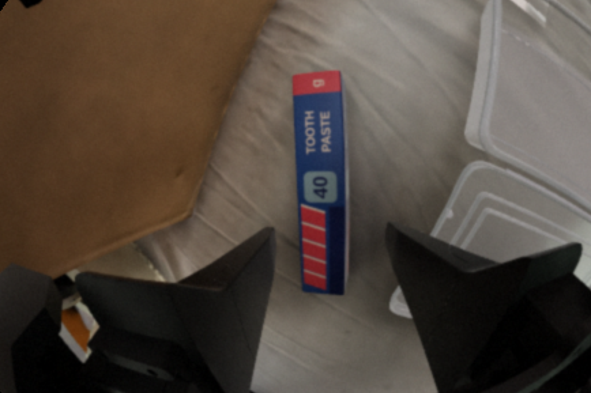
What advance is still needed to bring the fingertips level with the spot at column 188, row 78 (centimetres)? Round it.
approximately 2 cm
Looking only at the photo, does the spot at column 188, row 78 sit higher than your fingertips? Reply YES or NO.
YES
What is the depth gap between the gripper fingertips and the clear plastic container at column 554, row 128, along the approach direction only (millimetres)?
approximately 8 mm
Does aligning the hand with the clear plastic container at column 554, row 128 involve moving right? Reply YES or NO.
YES
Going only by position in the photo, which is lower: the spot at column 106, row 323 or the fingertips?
the spot at column 106, row 323
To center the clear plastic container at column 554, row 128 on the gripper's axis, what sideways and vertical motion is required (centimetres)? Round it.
right 15 cm, then up 6 cm
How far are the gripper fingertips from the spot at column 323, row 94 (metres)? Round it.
approximately 0.07 m
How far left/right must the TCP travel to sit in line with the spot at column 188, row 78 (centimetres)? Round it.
left 7 cm
